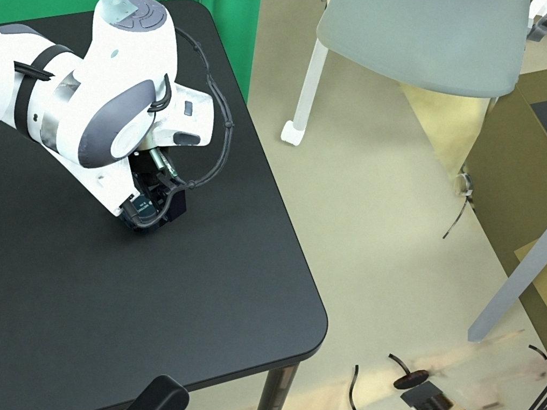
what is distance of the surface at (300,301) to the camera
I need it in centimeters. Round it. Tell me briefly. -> 102 cm from the camera.
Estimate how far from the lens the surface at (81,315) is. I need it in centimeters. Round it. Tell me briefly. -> Looks like 97 cm.
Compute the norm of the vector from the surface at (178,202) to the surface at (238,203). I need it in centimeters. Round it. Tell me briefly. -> Just about 18 cm.
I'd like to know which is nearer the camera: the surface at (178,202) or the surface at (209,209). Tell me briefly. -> Closer: the surface at (178,202)
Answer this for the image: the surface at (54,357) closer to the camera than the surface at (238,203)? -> yes
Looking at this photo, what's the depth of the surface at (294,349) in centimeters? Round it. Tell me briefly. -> Its depth is about 98 cm.
